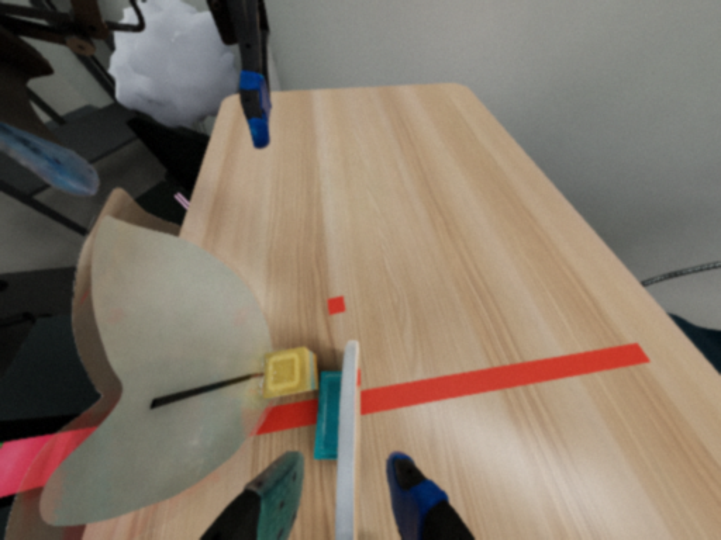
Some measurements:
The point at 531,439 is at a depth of 19.2 centimetres.
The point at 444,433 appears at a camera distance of 19.3 centimetres.
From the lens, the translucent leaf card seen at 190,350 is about 9.2 centimetres away.
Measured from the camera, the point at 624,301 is 26.0 centimetres away.
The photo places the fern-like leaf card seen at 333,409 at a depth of 18.1 centimetres.
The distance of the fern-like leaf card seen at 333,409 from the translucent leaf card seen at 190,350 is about 13.4 centimetres.
